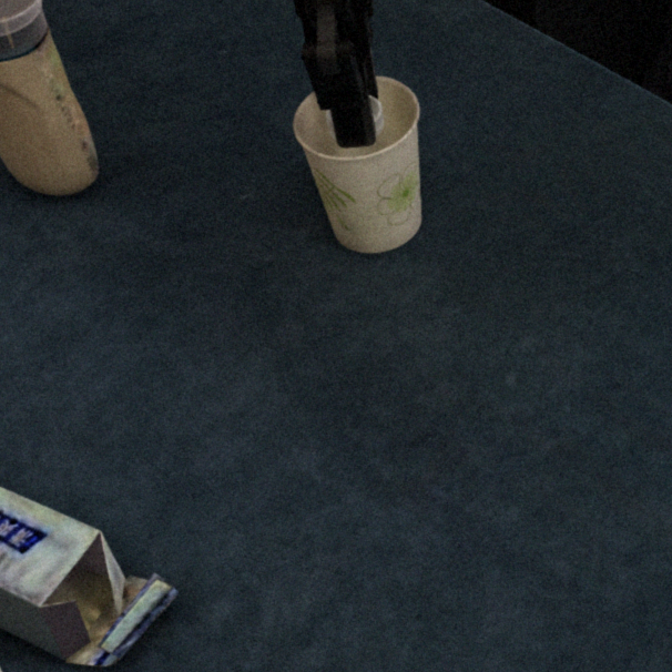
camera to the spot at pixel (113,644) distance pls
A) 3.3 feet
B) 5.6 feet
A)
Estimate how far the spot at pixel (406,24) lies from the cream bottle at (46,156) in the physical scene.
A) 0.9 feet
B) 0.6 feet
A)
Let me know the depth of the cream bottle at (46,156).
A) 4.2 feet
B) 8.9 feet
A)
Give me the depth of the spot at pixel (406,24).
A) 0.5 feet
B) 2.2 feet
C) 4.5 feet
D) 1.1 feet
C)
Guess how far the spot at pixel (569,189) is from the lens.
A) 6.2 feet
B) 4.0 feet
B)
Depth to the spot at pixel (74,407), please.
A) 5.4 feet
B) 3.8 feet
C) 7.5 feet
B)
